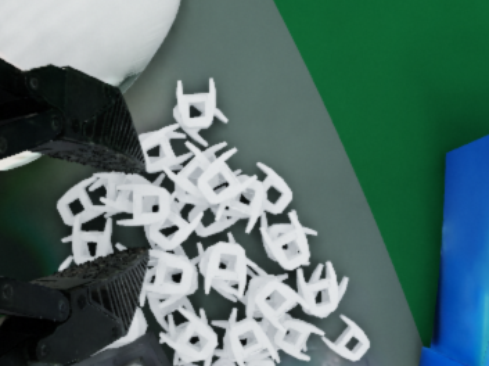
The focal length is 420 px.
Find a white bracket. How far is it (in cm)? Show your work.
Location: (140, 192)
Edge pixels: (143, 184), (143, 224)
Apparent size = 224 - 184 = 40 px
Actual size: about 2.1 cm
Distance = focal length * actual size / apparent size = 420 * 2.1 / 40 = 22.1 cm
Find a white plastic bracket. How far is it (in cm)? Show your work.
Location: (171, 286)
Edge pixels: (165, 293), (173, 253)
Apparent size = sqrt((173 - 165)^2 + (293 - 253)^2) = 41 px
Actual size: about 2.3 cm
Distance = focal length * actual size / apparent size = 420 * 2.3 / 41 = 23.6 cm
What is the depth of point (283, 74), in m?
0.258
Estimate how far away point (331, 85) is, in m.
0.265
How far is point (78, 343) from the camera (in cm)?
12.3
